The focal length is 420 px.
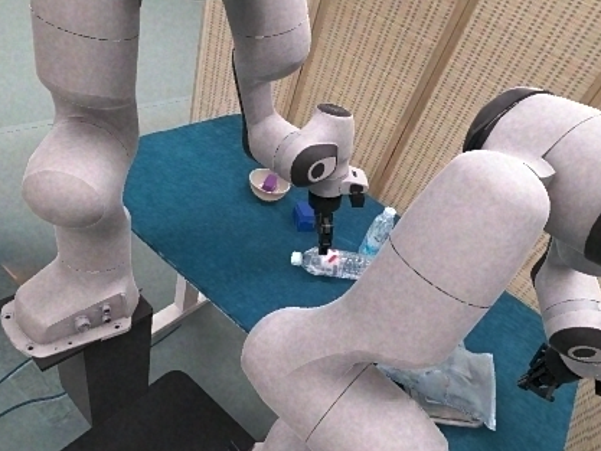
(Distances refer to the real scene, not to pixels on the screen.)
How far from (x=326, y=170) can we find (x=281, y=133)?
10.5 centimetres

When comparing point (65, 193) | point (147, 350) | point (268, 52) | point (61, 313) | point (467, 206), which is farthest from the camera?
point (147, 350)

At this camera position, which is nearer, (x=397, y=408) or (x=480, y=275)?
(x=480, y=275)

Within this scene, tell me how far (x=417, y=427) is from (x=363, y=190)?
57.2cm

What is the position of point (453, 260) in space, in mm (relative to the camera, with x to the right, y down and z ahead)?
(118, 27, 310)

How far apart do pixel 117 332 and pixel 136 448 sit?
2.023 ft

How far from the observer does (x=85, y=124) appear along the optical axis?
2.009 feet

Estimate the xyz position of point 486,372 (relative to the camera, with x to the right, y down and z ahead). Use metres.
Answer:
(0.426, 0.337, 0.900)

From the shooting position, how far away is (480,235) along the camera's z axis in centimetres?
30.2

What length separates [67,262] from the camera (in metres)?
0.725

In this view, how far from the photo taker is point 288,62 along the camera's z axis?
0.604m

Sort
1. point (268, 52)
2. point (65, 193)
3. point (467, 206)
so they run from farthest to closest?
point (268, 52) → point (65, 193) → point (467, 206)

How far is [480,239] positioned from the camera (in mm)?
302

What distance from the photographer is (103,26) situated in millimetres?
495

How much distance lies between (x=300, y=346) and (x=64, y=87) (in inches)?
16.19

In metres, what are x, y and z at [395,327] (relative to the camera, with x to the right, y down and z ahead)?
(0.081, 0.087, 0.341)

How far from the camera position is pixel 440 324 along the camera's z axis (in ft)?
1.079

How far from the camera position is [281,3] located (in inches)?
21.46

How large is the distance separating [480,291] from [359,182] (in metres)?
0.581

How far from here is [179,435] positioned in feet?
4.141

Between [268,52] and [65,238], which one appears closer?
[268,52]

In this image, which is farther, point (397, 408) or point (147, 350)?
point (147, 350)

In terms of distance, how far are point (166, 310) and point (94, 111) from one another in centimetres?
124.0
